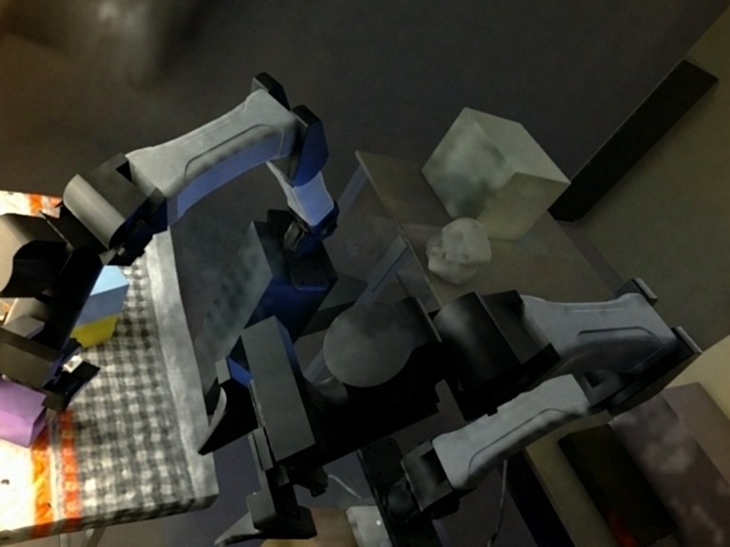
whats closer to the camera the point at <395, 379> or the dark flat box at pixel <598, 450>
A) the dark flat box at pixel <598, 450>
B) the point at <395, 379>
B) the point at <395, 379>

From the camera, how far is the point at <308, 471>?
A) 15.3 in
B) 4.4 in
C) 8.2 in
A) 15.3 in

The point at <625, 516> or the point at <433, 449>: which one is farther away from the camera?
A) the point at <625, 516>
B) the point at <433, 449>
A) the point at <625, 516>

